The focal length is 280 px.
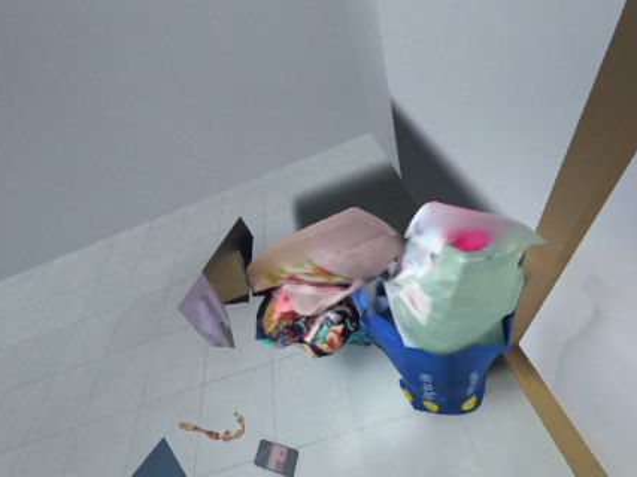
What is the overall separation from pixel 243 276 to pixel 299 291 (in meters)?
0.635

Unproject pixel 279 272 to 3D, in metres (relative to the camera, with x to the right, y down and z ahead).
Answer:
(-0.121, 0.105, 0.865)

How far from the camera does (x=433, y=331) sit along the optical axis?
63.8 cm

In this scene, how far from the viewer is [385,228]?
0.552m

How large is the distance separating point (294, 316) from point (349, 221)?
52.2 centimetres

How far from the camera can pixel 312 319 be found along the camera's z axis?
0.965m

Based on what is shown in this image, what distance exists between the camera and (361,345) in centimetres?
106.8

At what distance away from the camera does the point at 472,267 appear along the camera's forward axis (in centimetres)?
54.3

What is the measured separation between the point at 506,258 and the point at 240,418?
1.065 metres

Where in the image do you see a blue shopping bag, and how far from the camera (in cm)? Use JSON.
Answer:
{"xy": [455, 359], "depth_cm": 68.0}

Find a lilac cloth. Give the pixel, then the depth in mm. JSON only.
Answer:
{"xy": [205, 313], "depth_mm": 1418}

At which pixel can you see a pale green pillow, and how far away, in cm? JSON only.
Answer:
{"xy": [454, 258], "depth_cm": 54.2}

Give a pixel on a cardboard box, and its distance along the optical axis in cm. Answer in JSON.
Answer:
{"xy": [220, 272], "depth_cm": 157.1}

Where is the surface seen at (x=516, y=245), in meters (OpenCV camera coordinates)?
(0.400, 0.014, 0.544)

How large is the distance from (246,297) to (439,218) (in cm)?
111.3

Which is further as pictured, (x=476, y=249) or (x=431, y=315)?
(x=431, y=315)

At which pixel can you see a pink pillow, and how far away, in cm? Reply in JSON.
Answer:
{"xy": [348, 258], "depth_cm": 66.2}

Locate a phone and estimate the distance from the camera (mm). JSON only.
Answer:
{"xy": [279, 455], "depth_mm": 938}

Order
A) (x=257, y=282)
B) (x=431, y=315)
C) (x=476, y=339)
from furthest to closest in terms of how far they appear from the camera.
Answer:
(x=257, y=282) → (x=476, y=339) → (x=431, y=315)

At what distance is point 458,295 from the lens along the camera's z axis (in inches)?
22.03

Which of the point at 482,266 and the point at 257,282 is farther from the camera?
the point at 257,282

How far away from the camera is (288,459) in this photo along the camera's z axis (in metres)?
0.922

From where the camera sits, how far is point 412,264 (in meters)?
0.575
